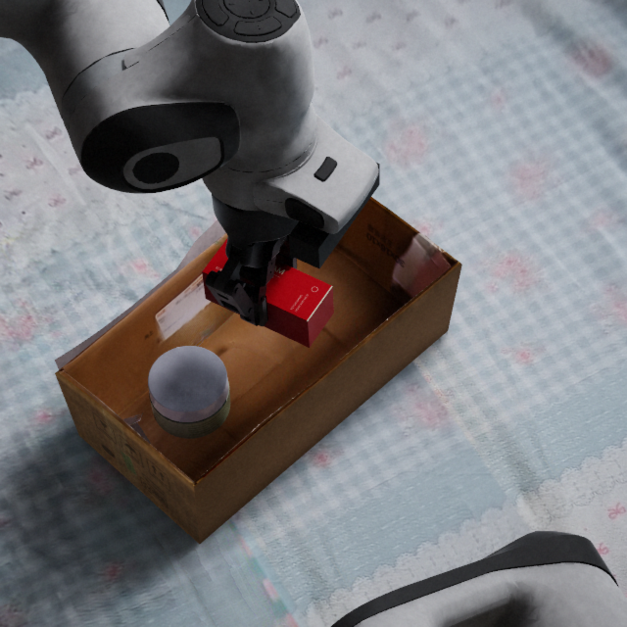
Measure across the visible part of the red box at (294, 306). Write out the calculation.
Actual size: about 5.4 cm
Opposite edges: (282, 334), (309, 275)
Size in pixels = sqrt((309 - 282)^2 + (334 - 275)^2) = 65 px
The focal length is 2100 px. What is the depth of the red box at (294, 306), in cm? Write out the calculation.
Depth = focal length * actual size / size in pixels = 2100 * 5.4 / 65 = 174.5 cm
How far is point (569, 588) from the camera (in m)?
1.248
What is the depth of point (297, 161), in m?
1.504
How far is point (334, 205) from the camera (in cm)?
150.5
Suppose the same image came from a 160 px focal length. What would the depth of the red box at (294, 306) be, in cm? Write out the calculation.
Depth = focal length * actual size / size in pixels = 160 * 5.4 / 65 = 13.3 cm
